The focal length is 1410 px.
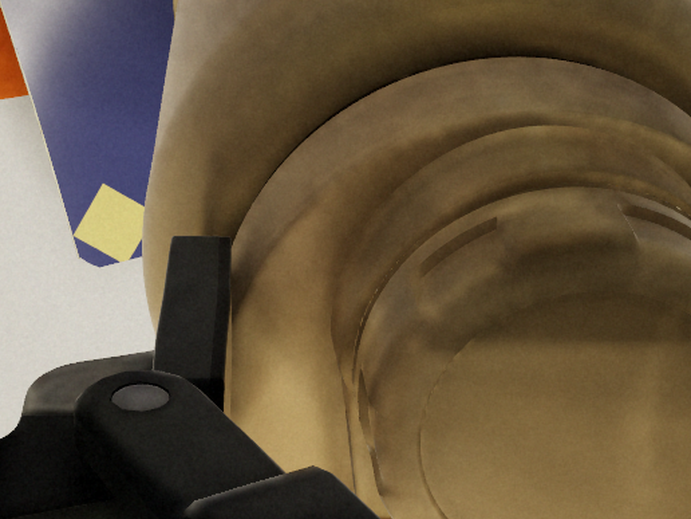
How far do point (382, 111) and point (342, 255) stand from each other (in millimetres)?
18

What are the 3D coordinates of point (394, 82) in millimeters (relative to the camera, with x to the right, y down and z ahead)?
(6, -21, 166)

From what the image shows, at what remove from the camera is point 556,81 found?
6.18 inches

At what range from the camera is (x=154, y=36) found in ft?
1.249

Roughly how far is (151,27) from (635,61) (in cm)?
23.0

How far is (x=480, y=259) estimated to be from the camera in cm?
12.9

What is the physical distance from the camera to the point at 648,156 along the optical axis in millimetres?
147

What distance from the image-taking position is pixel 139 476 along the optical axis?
109 mm

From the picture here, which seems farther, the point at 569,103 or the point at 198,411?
the point at 569,103

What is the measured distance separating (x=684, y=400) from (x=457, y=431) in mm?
21

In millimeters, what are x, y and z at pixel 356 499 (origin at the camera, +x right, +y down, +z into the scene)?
(1, 17, 100)

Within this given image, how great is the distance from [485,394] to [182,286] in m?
0.036

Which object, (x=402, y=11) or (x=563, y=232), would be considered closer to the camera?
(x=563, y=232)

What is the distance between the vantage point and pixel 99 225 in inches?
15.73

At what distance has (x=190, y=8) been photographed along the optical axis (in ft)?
0.763

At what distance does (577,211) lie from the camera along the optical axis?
0.130 metres

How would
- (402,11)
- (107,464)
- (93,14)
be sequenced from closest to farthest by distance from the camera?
(107,464), (402,11), (93,14)

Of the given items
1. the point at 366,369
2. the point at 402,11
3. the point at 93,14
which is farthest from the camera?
the point at 93,14

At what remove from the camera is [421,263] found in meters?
0.134

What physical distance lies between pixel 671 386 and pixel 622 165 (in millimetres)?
23

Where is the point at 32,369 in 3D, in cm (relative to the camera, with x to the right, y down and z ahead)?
(-10.5, 3.7, 46.7)

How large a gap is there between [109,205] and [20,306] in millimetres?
78
